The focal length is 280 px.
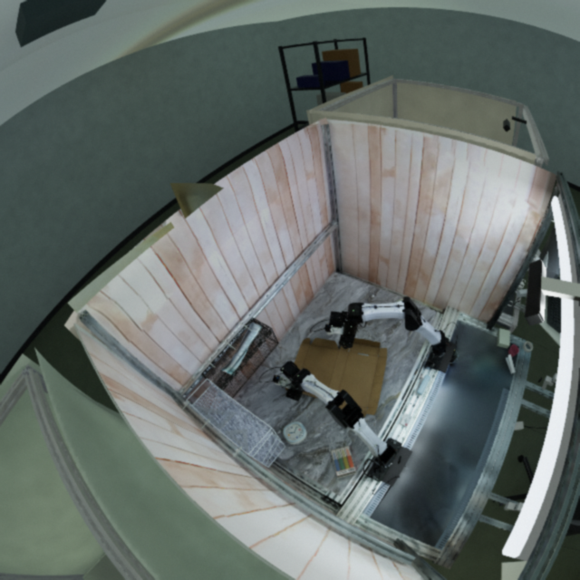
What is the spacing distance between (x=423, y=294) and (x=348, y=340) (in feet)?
2.043

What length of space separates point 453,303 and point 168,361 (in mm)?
1469

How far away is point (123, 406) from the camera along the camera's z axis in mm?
444

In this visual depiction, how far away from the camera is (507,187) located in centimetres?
83.7

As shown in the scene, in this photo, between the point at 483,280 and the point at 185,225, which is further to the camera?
the point at 483,280

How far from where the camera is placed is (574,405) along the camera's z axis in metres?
0.273

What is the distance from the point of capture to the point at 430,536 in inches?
30.10

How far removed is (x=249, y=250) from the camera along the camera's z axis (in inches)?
44.57

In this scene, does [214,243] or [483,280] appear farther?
[483,280]

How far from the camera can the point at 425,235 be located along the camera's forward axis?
4.196 feet

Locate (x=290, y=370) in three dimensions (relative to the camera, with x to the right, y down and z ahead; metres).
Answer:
(0.002, 0.338, 1.168)

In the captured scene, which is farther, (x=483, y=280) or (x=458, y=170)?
(x=483, y=280)

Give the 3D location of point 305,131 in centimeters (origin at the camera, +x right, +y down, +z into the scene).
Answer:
(6.8, -68.2, 109.7)

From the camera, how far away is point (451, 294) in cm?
140.7

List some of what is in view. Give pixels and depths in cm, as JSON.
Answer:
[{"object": "black wire basket", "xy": [250, 321], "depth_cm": 120.6}, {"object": "white wire basket rack", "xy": [265, 462], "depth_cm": 96.6}]

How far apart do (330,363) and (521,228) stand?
1.110 m

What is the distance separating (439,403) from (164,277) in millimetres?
1285

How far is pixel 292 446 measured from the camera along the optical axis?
1.164 metres
